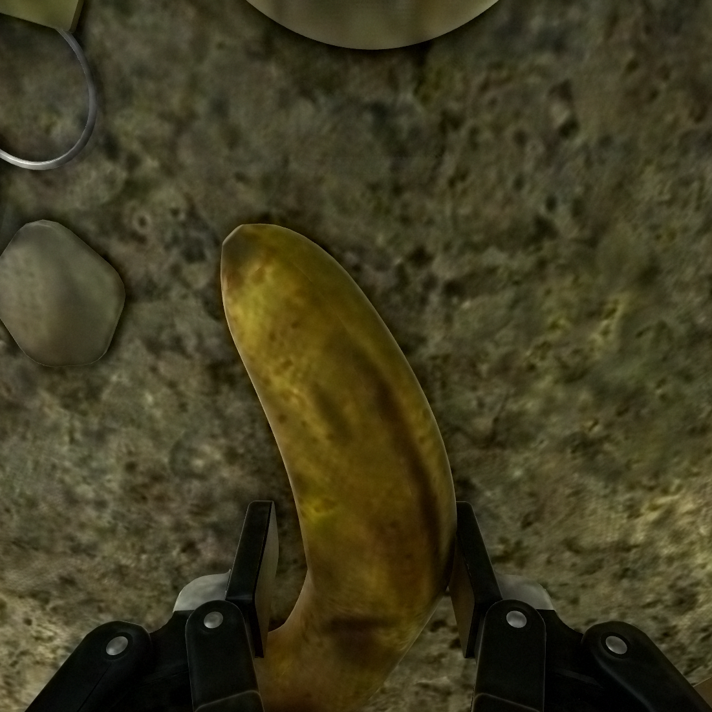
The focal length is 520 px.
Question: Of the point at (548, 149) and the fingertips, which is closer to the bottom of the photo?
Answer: the fingertips

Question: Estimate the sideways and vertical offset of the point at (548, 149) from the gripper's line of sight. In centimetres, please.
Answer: right: 4.1 cm and up: 10.0 cm

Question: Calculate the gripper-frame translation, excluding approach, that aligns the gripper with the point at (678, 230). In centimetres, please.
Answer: right: 7.5 cm and up: 8.2 cm

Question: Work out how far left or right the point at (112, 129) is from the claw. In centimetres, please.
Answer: left: 5.5 cm

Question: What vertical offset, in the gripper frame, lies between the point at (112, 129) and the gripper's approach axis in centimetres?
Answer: up: 10.4 cm

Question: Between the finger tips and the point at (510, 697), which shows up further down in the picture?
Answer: the point at (510, 697)

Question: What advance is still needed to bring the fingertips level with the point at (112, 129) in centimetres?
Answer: approx. 0.7 cm

